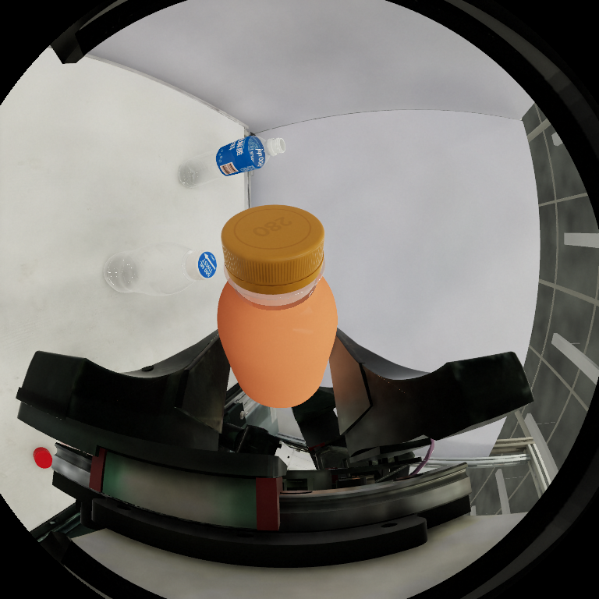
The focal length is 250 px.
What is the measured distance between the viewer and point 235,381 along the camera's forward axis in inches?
23.91

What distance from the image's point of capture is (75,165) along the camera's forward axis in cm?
20.8

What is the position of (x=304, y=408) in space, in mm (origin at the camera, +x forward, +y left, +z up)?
(277, -6, -131)

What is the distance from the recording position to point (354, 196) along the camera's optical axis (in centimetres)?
58.9

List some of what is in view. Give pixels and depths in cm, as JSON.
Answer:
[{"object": "clear bottle", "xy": [241, 153], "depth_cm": 34.1}, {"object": "orange brown bottle cap", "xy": [279, 235], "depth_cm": 8.5}]

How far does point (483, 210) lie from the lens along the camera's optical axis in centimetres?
46.4

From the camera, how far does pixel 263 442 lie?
0.446 metres

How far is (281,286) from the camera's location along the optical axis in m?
0.084

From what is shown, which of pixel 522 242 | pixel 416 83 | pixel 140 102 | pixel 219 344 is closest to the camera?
pixel 219 344

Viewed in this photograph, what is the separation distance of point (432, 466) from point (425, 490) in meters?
0.867

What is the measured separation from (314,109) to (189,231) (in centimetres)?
46.6

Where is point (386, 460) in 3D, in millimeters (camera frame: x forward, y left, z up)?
(79, -35, -64)

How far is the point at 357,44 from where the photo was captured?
26.4 centimetres

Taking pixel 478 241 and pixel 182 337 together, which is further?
pixel 478 241

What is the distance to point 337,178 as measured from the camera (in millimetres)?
594

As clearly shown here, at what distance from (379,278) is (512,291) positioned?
0.374m

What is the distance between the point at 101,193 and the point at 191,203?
20.2cm

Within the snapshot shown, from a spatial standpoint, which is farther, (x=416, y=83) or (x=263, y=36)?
(x=416, y=83)
